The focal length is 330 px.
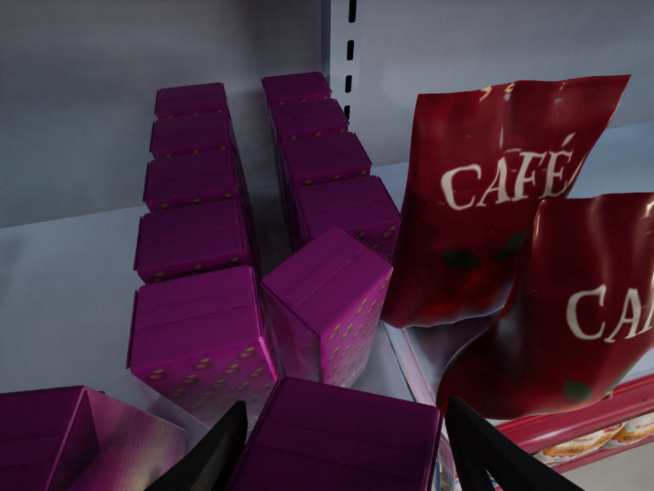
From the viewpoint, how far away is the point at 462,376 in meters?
0.225

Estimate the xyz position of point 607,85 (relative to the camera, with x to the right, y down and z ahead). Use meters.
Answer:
(0.155, -0.088, 0.181)

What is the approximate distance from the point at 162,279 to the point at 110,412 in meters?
0.055

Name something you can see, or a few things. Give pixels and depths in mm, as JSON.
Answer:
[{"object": "purple drink pack", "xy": [317, 305], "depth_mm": 132}]

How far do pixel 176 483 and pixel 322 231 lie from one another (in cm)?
10.6

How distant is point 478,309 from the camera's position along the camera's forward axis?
25.4 cm

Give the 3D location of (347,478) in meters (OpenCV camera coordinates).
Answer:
(0.006, 0.068, 0.096)

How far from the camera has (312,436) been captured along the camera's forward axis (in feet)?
0.334

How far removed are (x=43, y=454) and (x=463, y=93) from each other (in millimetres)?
219

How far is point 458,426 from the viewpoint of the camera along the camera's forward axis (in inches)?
4.54

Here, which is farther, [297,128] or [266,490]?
[297,128]

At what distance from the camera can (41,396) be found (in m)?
0.109

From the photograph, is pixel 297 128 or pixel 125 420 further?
pixel 297 128

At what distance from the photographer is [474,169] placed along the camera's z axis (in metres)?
0.183

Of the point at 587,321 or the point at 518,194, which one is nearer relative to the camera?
the point at 587,321

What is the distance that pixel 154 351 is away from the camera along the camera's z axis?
0.120m

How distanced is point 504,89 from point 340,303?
146 millimetres

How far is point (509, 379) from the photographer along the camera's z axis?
19.4cm
